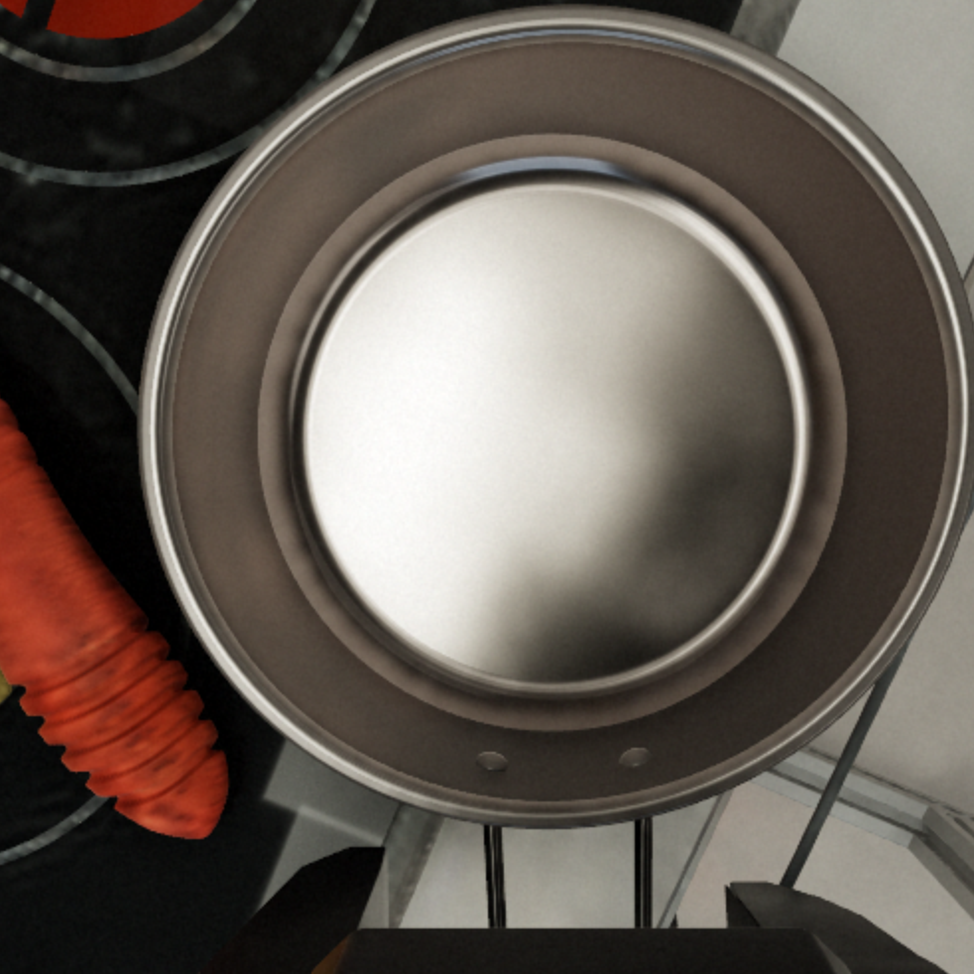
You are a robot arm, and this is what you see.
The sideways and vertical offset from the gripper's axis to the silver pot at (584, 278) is 0.4 centimeters to the right and 8.8 centimeters up.
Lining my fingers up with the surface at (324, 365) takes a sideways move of 3.5 centimeters to the left.
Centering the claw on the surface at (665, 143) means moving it 1.4 centimeters to the right and 10.4 centimeters up.
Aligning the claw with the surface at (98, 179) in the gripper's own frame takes 7.0 centimeters to the left and 10.4 centimeters up.
